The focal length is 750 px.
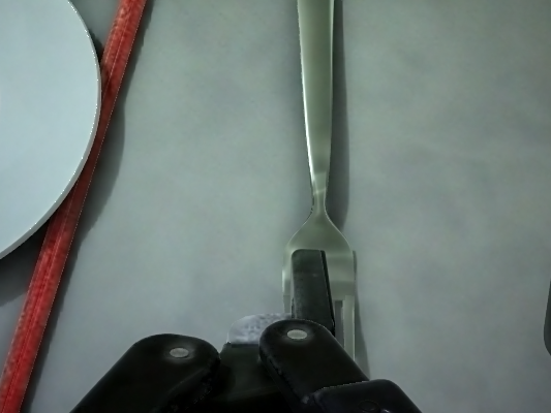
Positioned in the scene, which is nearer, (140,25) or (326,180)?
(326,180)

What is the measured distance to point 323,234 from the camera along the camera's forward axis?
251mm

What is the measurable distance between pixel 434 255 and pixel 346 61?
0.079 metres

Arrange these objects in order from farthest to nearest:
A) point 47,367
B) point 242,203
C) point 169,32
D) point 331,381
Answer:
point 169,32
point 242,203
point 47,367
point 331,381

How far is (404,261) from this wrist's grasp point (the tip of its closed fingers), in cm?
8.6

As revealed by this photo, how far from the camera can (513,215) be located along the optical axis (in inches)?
10.25

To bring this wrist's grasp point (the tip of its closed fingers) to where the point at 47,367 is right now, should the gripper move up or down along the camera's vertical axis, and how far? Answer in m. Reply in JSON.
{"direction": "down", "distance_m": 0.033}

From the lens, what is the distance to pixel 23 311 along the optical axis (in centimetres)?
24.1

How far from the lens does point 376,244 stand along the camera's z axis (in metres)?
0.256

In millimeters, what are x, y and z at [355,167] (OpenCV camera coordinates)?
(28, -14, 265)

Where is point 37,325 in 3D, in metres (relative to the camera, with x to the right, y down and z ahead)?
(-0.075, 0.038, 0.239)

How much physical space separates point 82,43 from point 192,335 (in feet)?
0.361

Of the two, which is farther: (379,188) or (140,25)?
(140,25)

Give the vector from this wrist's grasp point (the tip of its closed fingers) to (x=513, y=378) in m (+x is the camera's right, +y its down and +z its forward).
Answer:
(0.041, 0.037, 0.073)

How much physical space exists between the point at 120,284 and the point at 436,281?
0.345 feet

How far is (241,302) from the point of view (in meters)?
0.248

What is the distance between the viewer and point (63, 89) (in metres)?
0.264

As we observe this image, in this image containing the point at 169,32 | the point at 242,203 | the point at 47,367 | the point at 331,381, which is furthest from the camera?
the point at 169,32

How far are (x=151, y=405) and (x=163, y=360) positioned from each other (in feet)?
0.037

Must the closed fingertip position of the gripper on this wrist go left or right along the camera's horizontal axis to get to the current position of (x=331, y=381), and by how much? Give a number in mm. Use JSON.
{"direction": "left", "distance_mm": 27}

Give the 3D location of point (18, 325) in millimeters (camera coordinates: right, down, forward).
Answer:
(-82, 38, 239)

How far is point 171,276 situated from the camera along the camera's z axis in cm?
25.1

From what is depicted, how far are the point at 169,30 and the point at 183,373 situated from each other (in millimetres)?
198

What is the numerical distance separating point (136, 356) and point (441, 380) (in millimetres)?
152

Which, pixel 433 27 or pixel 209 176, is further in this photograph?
pixel 433 27

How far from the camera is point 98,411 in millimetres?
99

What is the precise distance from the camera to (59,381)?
0.238 metres
